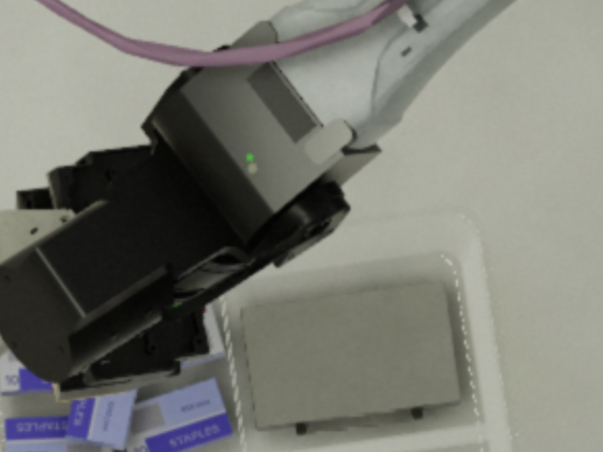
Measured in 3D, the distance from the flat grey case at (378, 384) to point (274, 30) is 0.40m.
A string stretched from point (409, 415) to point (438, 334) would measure 0.04m.
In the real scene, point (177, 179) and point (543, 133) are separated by 0.39m, point to point.
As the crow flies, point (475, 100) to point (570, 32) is 0.06m.
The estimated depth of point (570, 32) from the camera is 3.00m.
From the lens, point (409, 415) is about 2.96m away.
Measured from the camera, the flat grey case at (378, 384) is 2.96m away.
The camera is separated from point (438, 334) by 2.96m.
